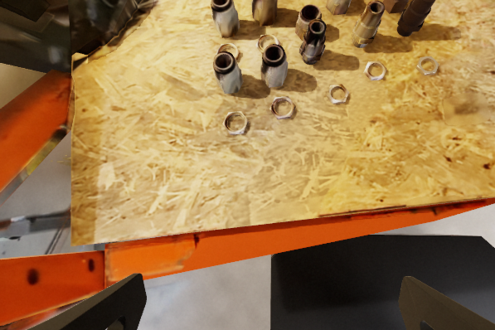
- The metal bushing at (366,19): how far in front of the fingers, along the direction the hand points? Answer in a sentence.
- The fingertips would draw even with the metal bushing at (366,19) after a forward move of 23.2 cm.
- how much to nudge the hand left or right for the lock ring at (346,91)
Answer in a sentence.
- The horizontal offset in the image from the tool tip to the lock ring at (346,91) is 8.2 cm to the right.
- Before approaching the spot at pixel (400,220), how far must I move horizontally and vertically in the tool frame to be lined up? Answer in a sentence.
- To line the gripper up with the spot at pixel (400,220) in its own frame, it should move 13.7 cm to the right and 7.3 cm down.
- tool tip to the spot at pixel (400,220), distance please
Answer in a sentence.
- The distance separating the spot at pixel (400,220) from the fingertips is 23.1 cm.
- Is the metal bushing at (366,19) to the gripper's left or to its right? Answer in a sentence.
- In this image, the metal bushing at (366,19) sits on the gripper's right.
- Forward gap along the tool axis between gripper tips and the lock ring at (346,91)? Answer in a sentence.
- For the fingertips to be even with the lock ring at (346,91), the arm must advance 23.1 cm.
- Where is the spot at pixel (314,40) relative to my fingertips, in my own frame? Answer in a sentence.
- The hand-frame displacement from the fingertips to the spot at pixel (314,40) is 4.1 cm to the right, 10.6 cm up and 21.8 cm forward.
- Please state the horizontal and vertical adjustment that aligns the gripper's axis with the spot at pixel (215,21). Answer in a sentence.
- Depth aside, aligning with the spot at pixel (215,21) needs a move of 6.7 cm to the left and 12.9 cm up.
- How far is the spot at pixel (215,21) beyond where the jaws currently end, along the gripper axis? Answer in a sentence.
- Along the tool axis, the spot at pixel (215,21) sits beyond the tool tip by 26.1 cm.
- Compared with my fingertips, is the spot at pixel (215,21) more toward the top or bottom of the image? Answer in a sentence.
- The spot at pixel (215,21) is closer to the top edge than the fingertips.
